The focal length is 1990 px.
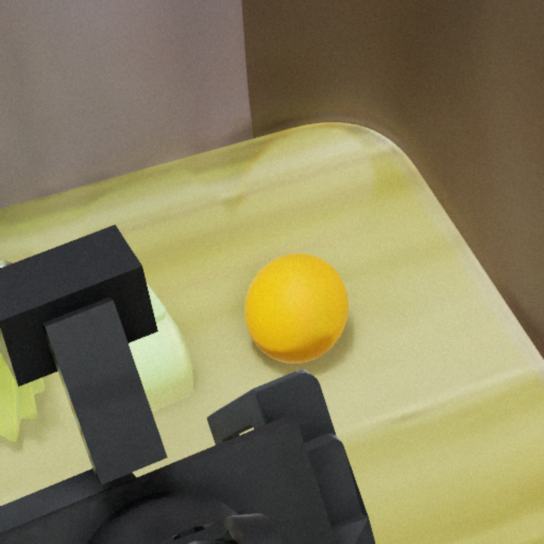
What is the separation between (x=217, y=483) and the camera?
57.5 centimetres

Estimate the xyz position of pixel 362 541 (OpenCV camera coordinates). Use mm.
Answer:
(28, 83, 611)

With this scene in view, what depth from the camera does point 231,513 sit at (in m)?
0.562

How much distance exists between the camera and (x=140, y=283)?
546 mm

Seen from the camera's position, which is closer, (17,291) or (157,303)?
(17,291)

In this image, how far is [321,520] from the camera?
1.925ft

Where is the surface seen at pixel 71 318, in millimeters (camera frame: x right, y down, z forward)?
(-54, 13, 538)

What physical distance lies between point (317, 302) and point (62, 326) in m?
0.298

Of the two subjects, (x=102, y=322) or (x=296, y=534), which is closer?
(x=102, y=322)

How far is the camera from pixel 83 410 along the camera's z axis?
0.543 meters

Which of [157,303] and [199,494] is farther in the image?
[157,303]

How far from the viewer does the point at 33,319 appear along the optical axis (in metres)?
0.538

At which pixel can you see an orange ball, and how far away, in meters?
[298, 309], 0.824 meters

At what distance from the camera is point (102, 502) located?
0.565 meters

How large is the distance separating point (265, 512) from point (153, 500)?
1.44 inches

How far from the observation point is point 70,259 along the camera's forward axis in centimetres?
55.0

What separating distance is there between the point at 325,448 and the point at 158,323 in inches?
9.43

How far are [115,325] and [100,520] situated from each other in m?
0.061
